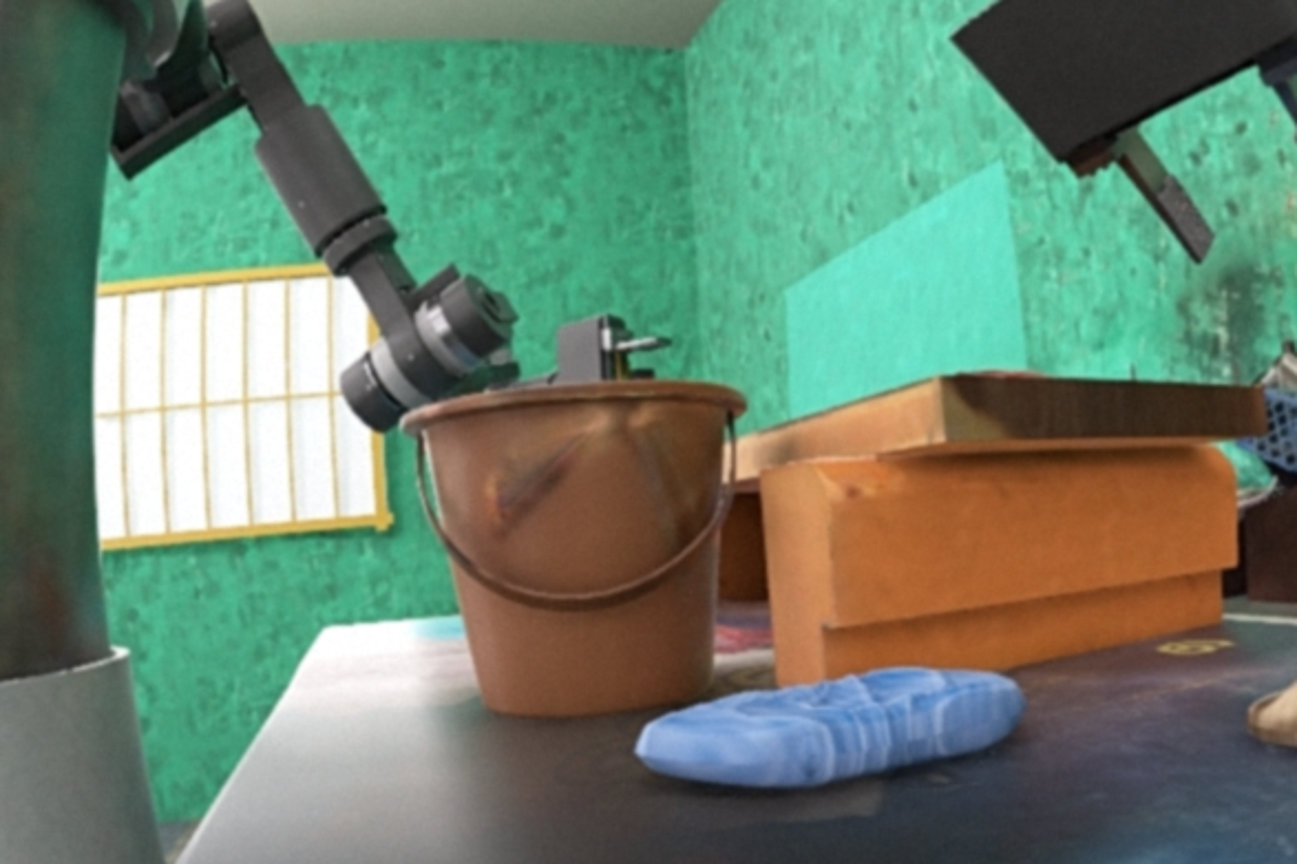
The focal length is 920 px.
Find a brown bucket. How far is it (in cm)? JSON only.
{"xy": [549, 584], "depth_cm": 39.0}
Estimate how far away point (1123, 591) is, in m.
0.471
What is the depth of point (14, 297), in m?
0.293
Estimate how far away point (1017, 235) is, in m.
1.563
